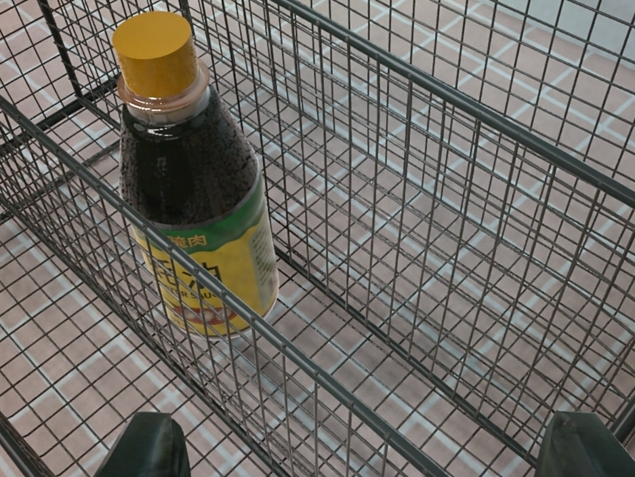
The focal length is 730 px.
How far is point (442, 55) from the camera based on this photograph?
1.721 feet

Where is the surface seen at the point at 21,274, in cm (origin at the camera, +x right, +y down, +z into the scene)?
(-17.0, 2.1, 42.0)

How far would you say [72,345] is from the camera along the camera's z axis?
1.277 feet

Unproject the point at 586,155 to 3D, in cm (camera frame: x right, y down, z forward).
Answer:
(10.8, -3.3, 29.2)

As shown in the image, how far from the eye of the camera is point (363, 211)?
0.437m

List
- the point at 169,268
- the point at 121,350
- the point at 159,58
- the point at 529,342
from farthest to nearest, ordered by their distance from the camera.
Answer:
1. the point at 121,350
2. the point at 169,268
3. the point at 529,342
4. the point at 159,58

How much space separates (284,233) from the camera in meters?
0.426

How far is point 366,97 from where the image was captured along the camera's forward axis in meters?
0.237

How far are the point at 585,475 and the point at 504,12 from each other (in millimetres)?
530

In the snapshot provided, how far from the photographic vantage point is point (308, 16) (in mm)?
232

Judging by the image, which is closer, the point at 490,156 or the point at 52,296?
the point at 52,296

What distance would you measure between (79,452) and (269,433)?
0.106 m

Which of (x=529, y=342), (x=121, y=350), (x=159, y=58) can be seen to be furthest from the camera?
(x=121, y=350)

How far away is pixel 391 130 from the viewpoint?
479 millimetres

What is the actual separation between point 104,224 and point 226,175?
201 mm

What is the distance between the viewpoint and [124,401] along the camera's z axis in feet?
1.206

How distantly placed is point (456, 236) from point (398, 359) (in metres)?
0.069

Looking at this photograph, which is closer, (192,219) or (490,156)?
(192,219)

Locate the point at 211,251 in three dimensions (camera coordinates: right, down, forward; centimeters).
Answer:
(-4.1, 0.5, 28.3)

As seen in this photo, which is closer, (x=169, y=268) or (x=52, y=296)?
(x=169, y=268)

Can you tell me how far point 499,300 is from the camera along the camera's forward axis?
0.393 m

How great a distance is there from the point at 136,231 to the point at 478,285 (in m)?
0.198

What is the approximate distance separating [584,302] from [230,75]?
287 mm
